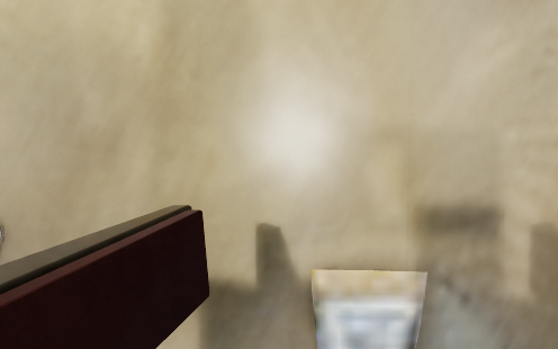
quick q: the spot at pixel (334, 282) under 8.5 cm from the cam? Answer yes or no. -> no
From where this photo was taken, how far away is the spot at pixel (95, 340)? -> ~7 cm
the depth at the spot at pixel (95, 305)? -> ~8 cm
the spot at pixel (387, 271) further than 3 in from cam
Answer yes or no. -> yes
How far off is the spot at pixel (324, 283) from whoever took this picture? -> ~15 cm
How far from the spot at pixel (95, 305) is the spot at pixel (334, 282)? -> ~9 cm
